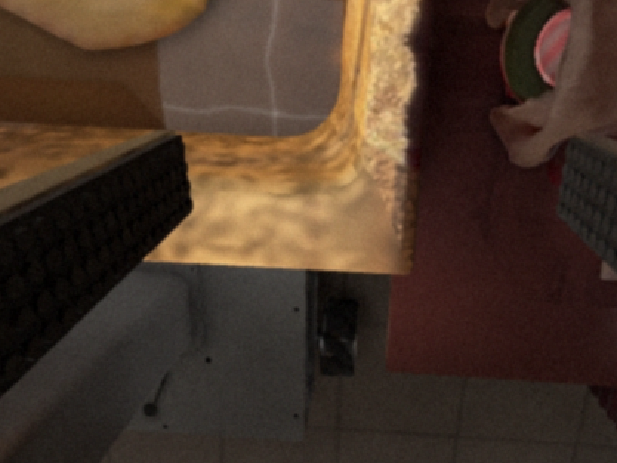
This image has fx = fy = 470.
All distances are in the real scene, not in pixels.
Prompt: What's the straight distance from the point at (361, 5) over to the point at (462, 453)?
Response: about 133.2cm

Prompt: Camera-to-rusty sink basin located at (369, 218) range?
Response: about 24.1cm

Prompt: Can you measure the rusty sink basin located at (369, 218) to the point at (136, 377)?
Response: about 56.6cm

